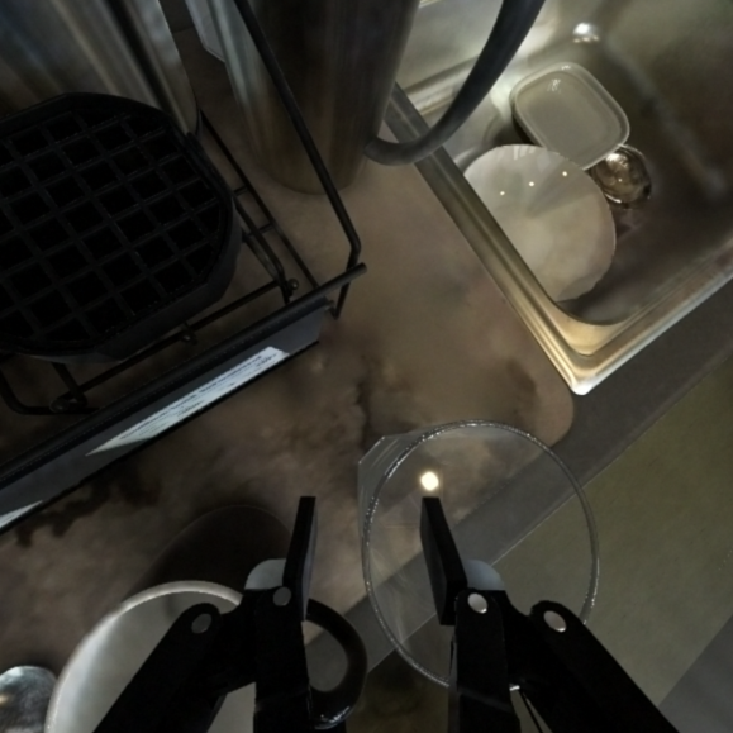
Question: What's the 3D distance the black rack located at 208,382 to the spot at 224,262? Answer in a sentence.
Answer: The 3D distance between the black rack located at 208,382 and the spot at 224,262 comes to 2.2 inches.

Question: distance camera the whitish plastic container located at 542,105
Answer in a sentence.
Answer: The whitish plastic container located at 542,105 sits 17.7 inches from the camera.

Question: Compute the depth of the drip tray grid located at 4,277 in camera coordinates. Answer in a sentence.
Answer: As far as I can tell, the drip tray grid located at 4,277 is 4.4 inches from the camera.

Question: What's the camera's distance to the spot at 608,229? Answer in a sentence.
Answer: In this image, the depth of the spot at 608,229 is roughly 16.4 inches.

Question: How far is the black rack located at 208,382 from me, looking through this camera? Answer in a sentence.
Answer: The range from the camera to the black rack located at 208,382 is 5.8 inches.

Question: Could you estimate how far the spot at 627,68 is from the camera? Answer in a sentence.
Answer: Measured from the camera, the spot at 627,68 is 19.7 inches away.

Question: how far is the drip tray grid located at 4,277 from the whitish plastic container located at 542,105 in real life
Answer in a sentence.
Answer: The distance separating the whitish plastic container located at 542,105 and the drip tray grid located at 4,277 is roughly 24.1 inches.

